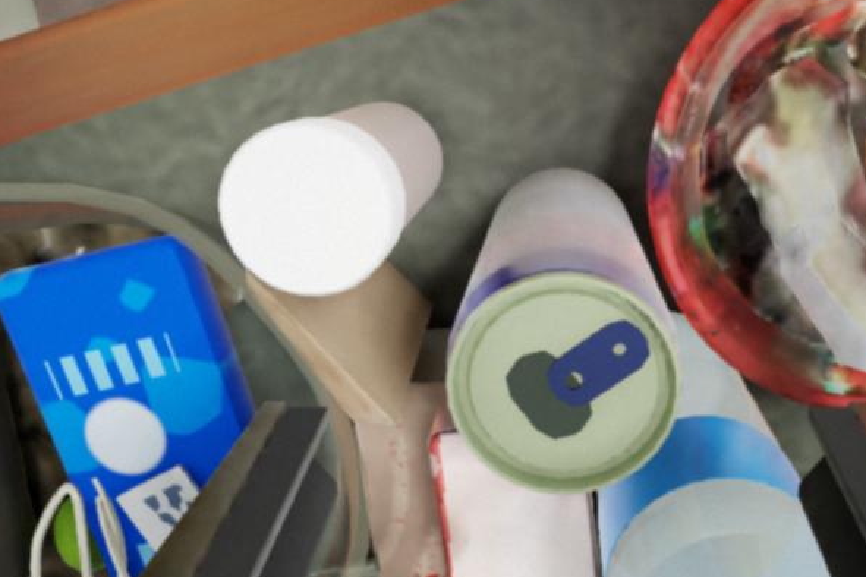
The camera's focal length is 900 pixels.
Q: For the next grasp on the spot at pixel column 846, row 71, shift left or shift right?
A) left B) right
A: B
Q: For the next grasp on the spot at pixel column 60, row 533, shift left or shift right?
A) right B) left
A: B
Q: What's the approach distance from the fingertips to the drink can (metres)?
A: 0.021 m
Q: What move in the gripper's own frame would carry the fingertips to the spot at pixel column 580, row 454?
A) 0.003 m right, 0.024 m up, 0.017 m forward B) 0.003 m right, 0.024 m down, 0.017 m forward
A: B
Q: After going 0.29 m forward, am I still short of the spot at pixel column 846, row 71?
A) Yes B) No
A: B
Q: After going 0.3 m forward, am I still short of the spot at pixel column 60, row 533?
A) Yes B) No
A: B
